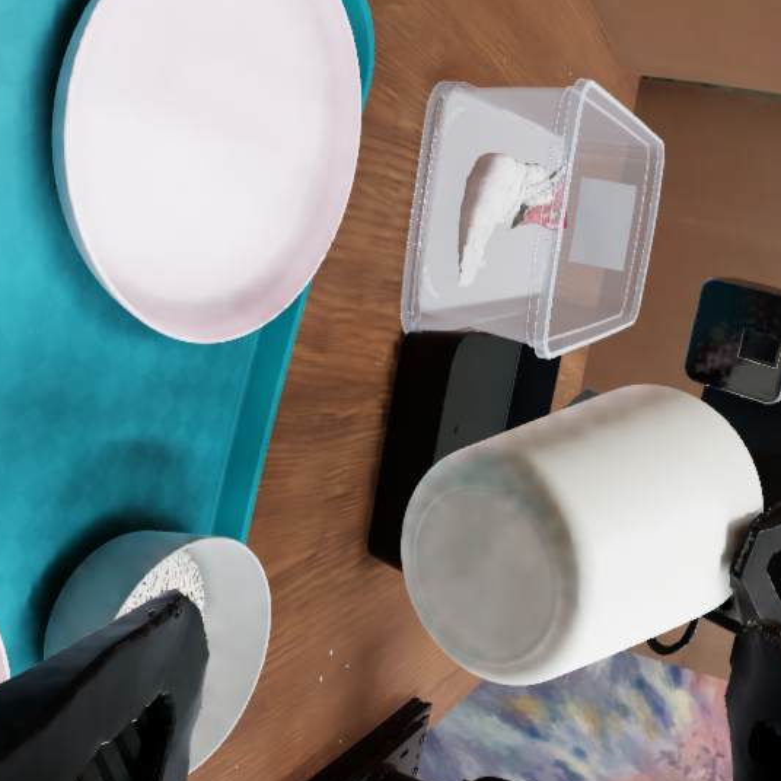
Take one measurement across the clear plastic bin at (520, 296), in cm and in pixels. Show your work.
Physical size ≈ 16.7 cm
Opposite edges: (525, 343), (562, 87)
Size in the image = √((562 − 525)² + (343 − 87)²) = 259 px
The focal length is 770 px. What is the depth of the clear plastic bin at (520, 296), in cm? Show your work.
Distance = focal length × physical size ÷ size in the image = 770 × 16.7 ÷ 259 = 49.6 cm
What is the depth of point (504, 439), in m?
0.177
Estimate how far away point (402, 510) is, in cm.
53.8
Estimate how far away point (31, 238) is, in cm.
23.8
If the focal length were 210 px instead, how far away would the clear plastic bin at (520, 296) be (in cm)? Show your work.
Distance = focal length × physical size ÷ size in the image = 210 × 16.7 ÷ 259 = 13.5 cm
